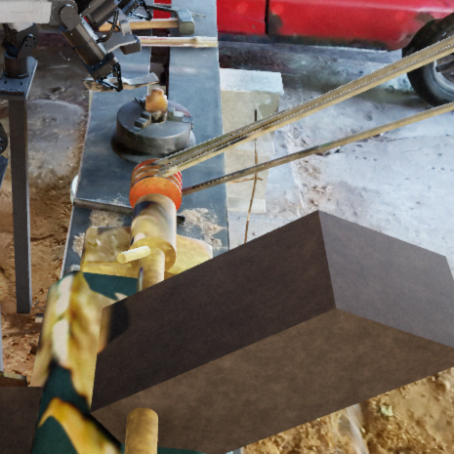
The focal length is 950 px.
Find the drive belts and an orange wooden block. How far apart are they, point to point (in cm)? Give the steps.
Drive belts: at (193, 148), depth ≈ 159.5 cm
Orange wooden block: at (151, 101), depth ≈ 223.4 cm
Gap across the image ≈ 19.5 cm
Depth gap = 223.4 - 159.5 = 63.9 cm
Distance = sqrt(gap across the image^2 + depth gap^2) = sqrt(19.5^2 + 63.9^2) = 66.8 cm
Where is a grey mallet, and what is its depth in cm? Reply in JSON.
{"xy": [187, 22], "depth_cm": 281.5}
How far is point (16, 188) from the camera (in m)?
2.706
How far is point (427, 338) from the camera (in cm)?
115.9
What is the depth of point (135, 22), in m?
2.816
